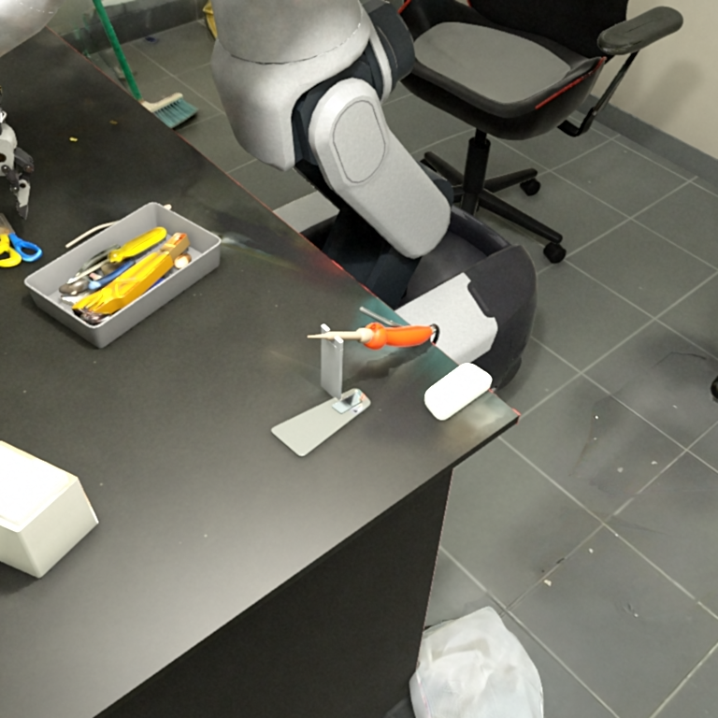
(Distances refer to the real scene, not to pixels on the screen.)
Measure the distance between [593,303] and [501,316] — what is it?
24.81 inches

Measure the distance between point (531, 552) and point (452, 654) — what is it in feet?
1.217

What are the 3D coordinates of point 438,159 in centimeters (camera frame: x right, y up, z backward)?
(23.8, 59.3, -251.9)

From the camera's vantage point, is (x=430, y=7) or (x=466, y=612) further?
(x=430, y=7)

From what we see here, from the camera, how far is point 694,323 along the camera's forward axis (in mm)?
2212

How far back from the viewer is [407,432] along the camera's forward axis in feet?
3.010

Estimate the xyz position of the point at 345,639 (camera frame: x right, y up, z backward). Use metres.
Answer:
(-0.018, -0.372, -1.121)

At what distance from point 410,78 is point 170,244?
117.3 centimetres

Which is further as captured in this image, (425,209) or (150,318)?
(425,209)

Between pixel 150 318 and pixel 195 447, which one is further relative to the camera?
pixel 150 318

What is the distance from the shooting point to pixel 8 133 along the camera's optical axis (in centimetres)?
100.3

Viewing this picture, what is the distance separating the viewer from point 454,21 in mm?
2192

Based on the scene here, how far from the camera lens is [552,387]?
204.0cm

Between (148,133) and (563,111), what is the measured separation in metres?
1.043

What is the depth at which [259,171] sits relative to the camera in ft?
8.575

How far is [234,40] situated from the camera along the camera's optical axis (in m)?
1.223

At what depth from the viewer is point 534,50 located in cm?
214.7

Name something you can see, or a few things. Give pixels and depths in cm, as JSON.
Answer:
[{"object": "yellow screwdriver", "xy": [139, 244], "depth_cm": 107.7}, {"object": "soldering iron stand", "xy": [326, 419], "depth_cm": 92.0}, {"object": "office chair", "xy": [490, 60], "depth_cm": 209.8}, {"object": "broom", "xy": [165, 108], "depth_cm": 274.3}]
